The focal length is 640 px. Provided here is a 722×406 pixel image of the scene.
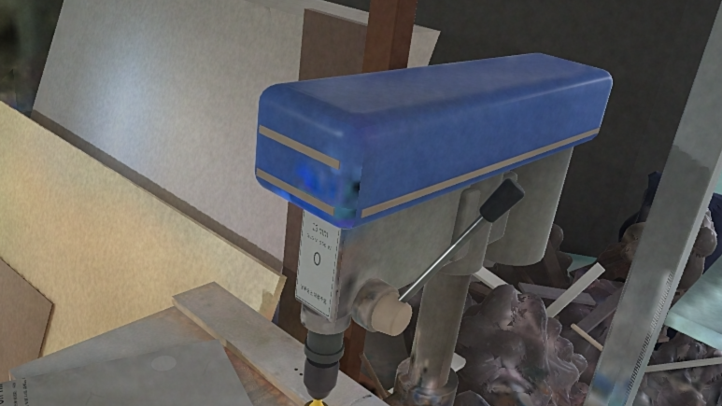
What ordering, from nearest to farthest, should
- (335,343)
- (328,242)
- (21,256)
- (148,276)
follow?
(328,242) < (335,343) < (148,276) < (21,256)

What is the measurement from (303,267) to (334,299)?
56 millimetres

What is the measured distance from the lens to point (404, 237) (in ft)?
2.594

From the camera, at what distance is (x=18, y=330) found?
1716 mm

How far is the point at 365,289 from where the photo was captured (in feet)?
2.453

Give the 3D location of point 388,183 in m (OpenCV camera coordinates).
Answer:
(0.027, -0.020, 0.635)

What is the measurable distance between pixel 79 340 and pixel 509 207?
1265 mm

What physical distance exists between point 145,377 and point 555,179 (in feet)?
2.220

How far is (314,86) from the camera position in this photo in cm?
67.0

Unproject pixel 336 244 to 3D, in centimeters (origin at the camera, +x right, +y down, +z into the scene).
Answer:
(-2.6, 4.5, 70.3)

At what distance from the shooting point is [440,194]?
28.65 inches

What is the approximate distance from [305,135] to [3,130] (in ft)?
5.191

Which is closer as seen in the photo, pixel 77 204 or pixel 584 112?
pixel 584 112

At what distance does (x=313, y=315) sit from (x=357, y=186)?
21.5 centimetres

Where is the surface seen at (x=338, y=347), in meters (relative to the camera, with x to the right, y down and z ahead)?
(-0.027, 0.177, 0.783)

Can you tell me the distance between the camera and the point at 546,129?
869mm

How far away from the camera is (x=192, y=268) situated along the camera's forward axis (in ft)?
4.454

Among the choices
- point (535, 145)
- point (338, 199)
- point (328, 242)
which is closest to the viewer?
point (338, 199)

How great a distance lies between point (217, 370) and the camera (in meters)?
0.956

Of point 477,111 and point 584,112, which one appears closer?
point 477,111

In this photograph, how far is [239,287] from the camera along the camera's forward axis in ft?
4.179

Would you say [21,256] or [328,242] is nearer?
[328,242]

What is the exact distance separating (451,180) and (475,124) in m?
0.069
